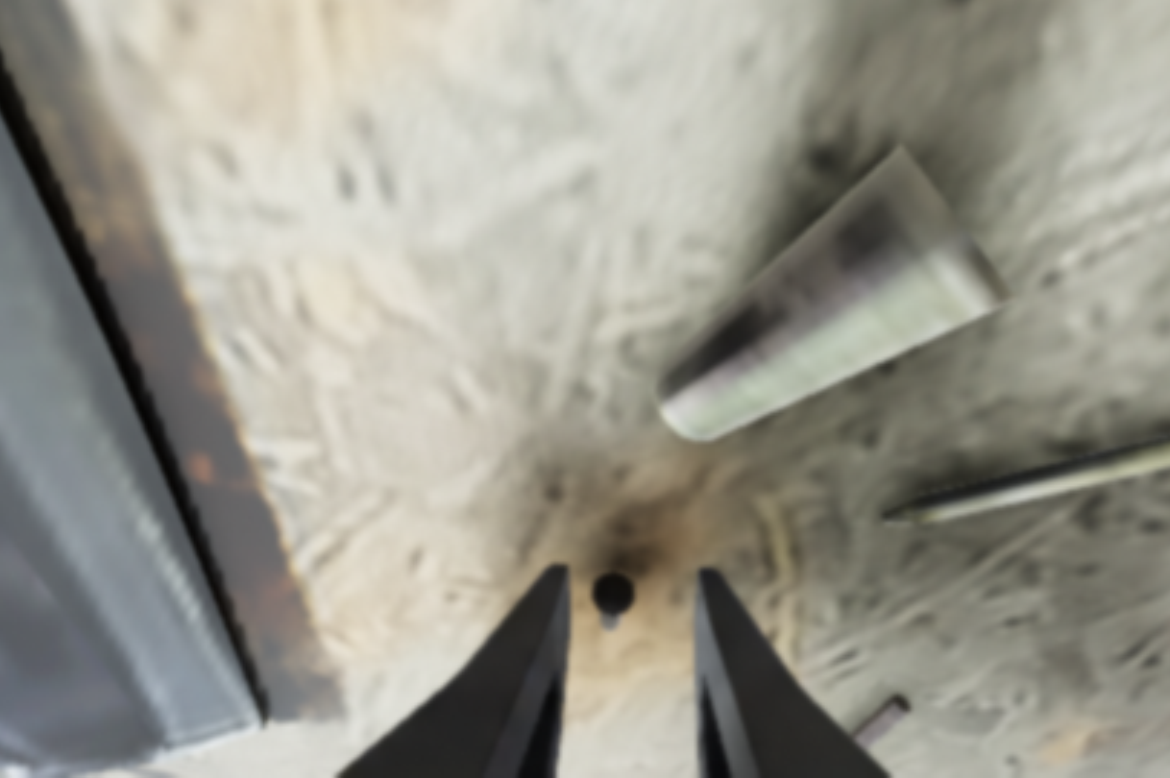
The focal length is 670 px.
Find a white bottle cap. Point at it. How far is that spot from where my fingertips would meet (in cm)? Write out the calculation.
Where the fingertips would meet: at (632, 596), depth ≈ 10.6 cm
White bottle cap: at (805, 301), depth ≈ 7.1 cm
Ahead = object depth − fingertip depth = 7.1 − 10.6 = -3.5 cm
Right of the fingertips ≈ 1.8 cm
Down from the fingertips ≈ -4.3 cm
Straight-line distance = √(ahead² + right² + down²) = √((-3.5)² + 1.8² + (-4.3)²) = 5.8 cm
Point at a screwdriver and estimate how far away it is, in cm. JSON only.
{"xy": [975, 491], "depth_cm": 9.7}
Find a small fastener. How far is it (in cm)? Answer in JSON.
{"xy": [609, 592], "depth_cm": 10.7}
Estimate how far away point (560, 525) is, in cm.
10.8
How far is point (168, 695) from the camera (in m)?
0.119
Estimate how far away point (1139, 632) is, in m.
0.117
